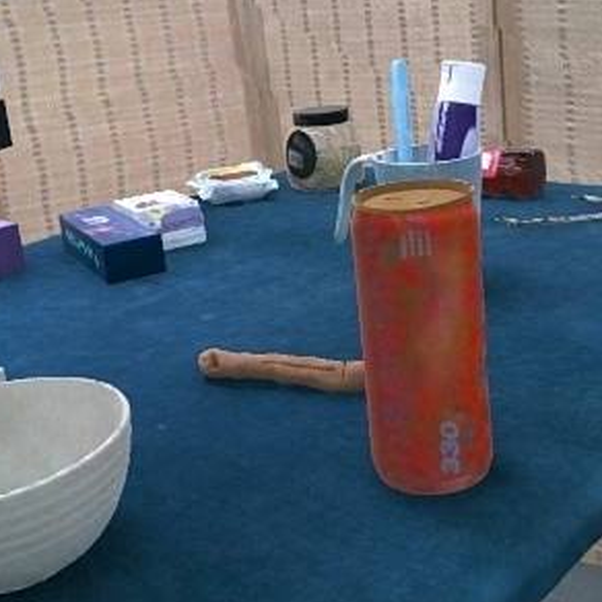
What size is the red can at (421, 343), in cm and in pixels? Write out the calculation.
Real size ≈ 14.5 cm
Edge pixels: (412, 179), (430, 494)
Size in pixels = √((430 - 412)² + (494 - 179)²) = 316 px
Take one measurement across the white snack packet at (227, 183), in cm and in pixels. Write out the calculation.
Real size ≈ 8.7 cm
Edge pixels: (198, 189), (269, 177)
Size in pixels = √((269 - 198)² + (189 - 177)²) = 72 px
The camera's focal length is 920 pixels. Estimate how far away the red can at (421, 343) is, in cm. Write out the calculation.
Distance from the camera = focal length · real size / size in pixels = 920 · 14.5 / 316 = 42.2 cm
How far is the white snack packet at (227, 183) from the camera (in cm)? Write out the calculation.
Distance from the camera = focal length · real size / size in pixels = 920 · 8.7 / 72 = 111.2 cm
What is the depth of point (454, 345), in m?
0.399
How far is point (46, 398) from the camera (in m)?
0.439
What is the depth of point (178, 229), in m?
0.883
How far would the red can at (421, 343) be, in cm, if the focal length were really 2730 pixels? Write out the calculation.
Distance from the camera = focal length · real size / size in pixels = 2730 · 14.5 / 316 = 125.3 cm
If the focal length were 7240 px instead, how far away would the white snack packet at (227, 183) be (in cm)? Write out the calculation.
Distance from the camera = focal length · real size / size in pixels = 7240 · 8.7 / 72 = 874.8 cm
